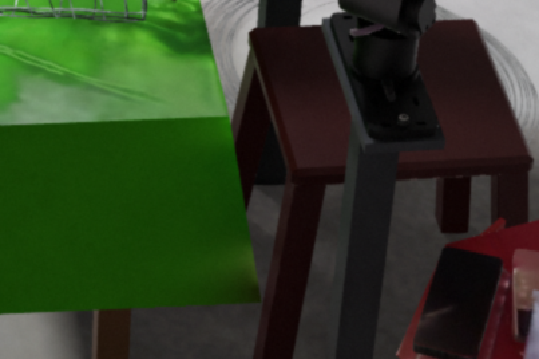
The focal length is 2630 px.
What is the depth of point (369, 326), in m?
2.820
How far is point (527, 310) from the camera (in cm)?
259.7
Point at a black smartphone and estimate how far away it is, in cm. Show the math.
Location: (462, 283)
Opposite edges: (426, 296), (489, 314)
Size in the image = √((489 − 426)² + (314 − 296)²) = 66 px
True size ≈ 6.5 cm
Distance = focal length × true size ÷ size in the image = 2630 × 6.5 ÷ 66 = 259.0 cm
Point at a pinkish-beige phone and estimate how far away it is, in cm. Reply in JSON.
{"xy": [532, 277], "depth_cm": 263.6}
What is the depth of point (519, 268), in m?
2.644
